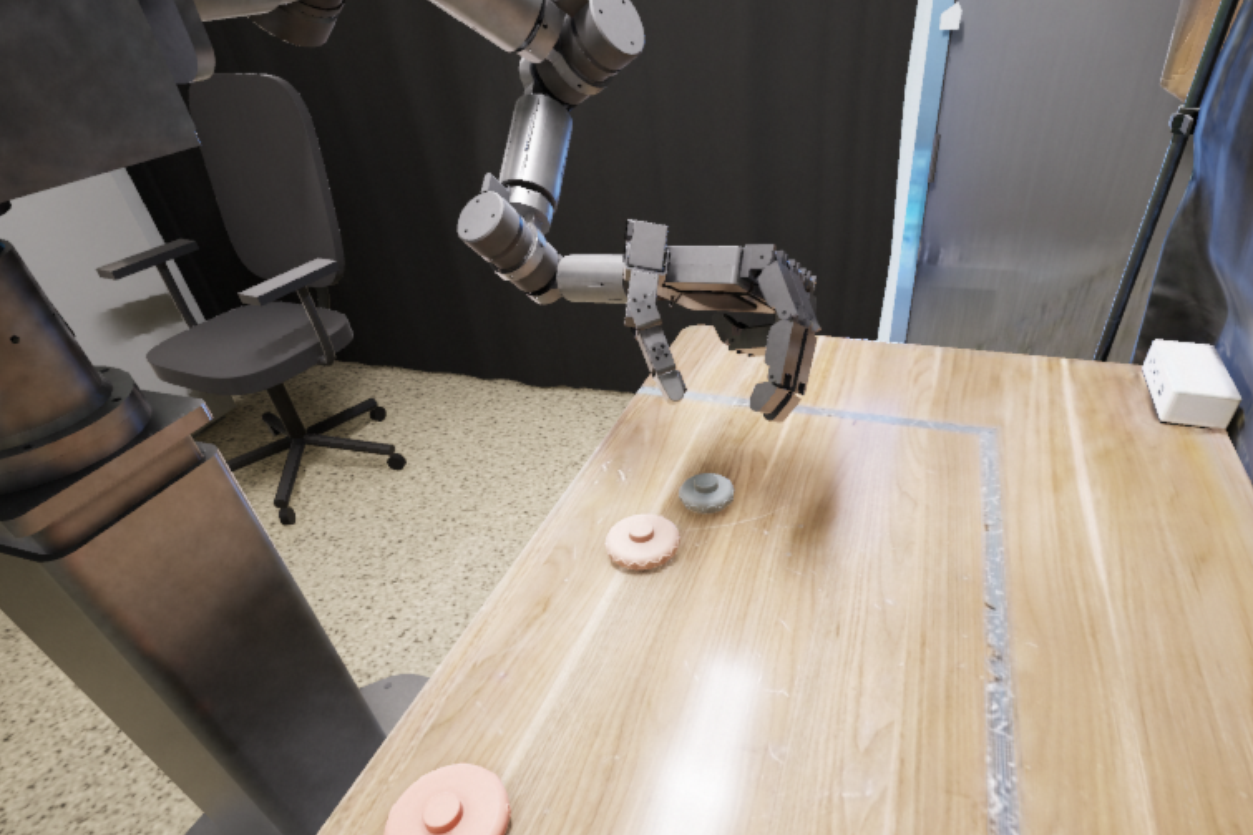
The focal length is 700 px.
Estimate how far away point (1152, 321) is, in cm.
99.5
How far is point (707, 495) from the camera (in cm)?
76.0
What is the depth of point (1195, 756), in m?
0.52
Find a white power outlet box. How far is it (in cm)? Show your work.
Location: (1200, 380)
Opposite edges: (1145, 380), (1236, 389)
Span in the image = sqrt((1236 - 1145)^2 + (389 - 380)^2) = 91 px
Real span ≈ 10.7 cm
Distance = focal length * real span / span in the image = 700 * 10.7 / 91 = 82.3 cm
